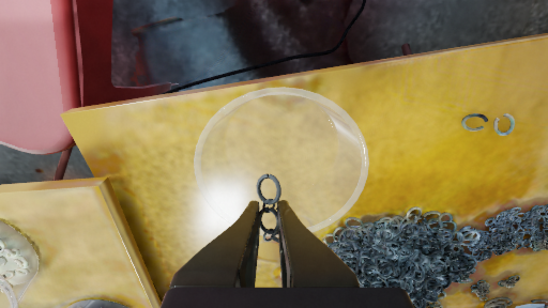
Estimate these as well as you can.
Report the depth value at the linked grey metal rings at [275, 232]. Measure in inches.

About 6.1 inches.

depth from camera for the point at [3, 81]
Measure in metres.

About 0.315 metres.

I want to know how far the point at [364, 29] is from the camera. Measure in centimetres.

About 62.2 centimetres.

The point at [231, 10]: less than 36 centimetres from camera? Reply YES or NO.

NO.

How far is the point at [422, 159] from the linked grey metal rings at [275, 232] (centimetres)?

About 14.4 centimetres.

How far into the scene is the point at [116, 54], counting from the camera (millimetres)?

About 661 millimetres.

